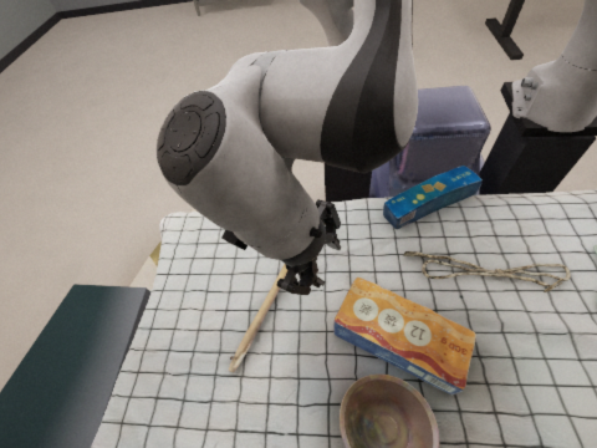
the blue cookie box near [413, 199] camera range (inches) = 25.8
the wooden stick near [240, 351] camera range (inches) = 21.2
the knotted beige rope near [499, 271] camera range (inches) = 23.1
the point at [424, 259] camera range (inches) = 24.8
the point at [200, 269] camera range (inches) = 26.0
